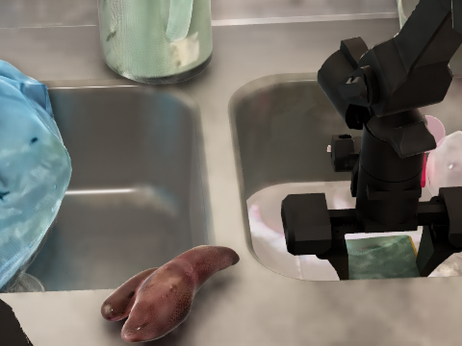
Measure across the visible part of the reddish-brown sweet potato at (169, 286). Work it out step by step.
Actual span ≈ 4.4 cm
Endpoints: (154, 272), (191, 306)
Span in pixels = √((191 − 154)² + (306 − 272)²) = 50 px
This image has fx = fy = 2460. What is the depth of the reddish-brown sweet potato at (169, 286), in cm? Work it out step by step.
Distance from the camera = focal length × actual span / span in pixels = 2460 × 4.4 / 50 = 216.5 cm
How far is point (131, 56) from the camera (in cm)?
242.0
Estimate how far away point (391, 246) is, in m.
2.33
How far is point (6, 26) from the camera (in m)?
2.52
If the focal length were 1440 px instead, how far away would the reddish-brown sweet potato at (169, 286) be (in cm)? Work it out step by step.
Distance from the camera = focal length × actual span / span in pixels = 1440 × 4.4 / 50 = 126.7 cm
